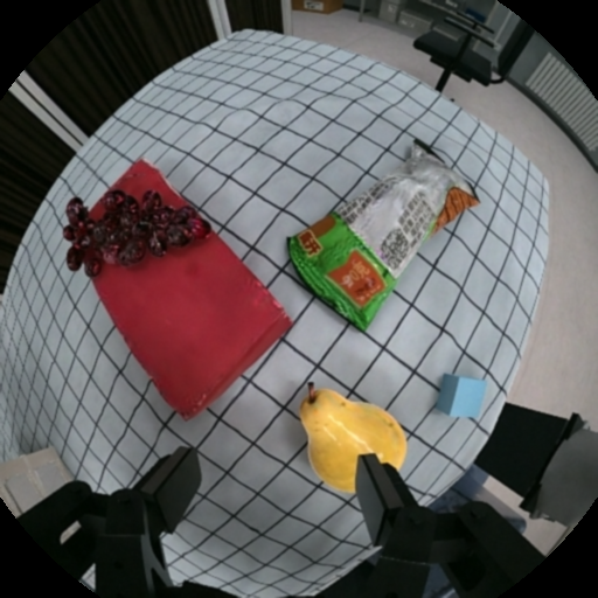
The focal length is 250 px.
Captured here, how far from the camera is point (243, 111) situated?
24.6 centimetres

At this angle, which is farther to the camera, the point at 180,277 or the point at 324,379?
the point at 324,379

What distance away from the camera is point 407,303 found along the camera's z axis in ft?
0.699

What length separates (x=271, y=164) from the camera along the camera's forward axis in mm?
240

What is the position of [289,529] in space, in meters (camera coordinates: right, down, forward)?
(-0.010, 0.244, 0.180)

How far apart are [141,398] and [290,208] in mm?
246

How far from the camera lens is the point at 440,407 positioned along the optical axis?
0.597ft

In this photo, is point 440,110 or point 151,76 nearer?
point 440,110

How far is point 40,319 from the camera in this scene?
0.222m

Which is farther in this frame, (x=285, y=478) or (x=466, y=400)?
(x=285, y=478)

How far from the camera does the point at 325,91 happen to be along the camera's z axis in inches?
10.01

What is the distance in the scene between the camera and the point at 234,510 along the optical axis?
18.8 centimetres

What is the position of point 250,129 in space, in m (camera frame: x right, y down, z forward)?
(-0.060, -0.209, 0.250)

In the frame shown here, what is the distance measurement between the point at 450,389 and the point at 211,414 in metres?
0.215

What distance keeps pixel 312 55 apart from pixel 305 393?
48.7 cm

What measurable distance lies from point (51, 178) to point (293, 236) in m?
0.696

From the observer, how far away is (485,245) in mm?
219
